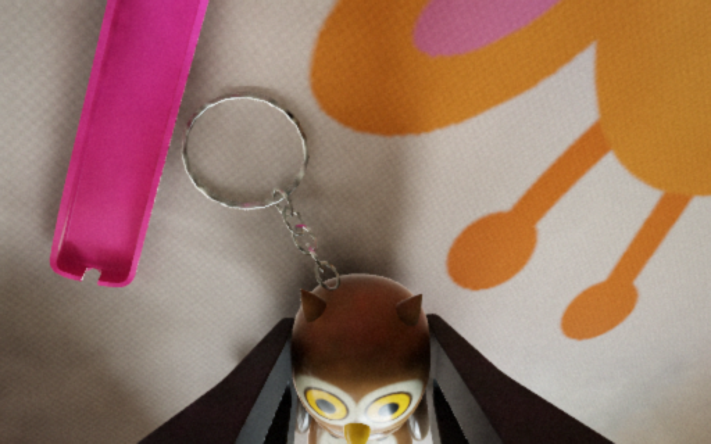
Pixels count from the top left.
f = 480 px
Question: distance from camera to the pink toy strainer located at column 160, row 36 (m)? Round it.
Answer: around 0.08 m

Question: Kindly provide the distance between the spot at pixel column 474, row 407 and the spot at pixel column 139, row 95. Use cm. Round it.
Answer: around 8 cm

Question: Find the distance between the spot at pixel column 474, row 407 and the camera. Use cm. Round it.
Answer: around 7 cm

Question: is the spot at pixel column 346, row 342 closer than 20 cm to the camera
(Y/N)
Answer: Y

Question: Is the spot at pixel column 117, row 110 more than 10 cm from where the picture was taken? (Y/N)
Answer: N

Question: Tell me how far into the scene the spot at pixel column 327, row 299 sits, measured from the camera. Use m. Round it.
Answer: around 0.10 m

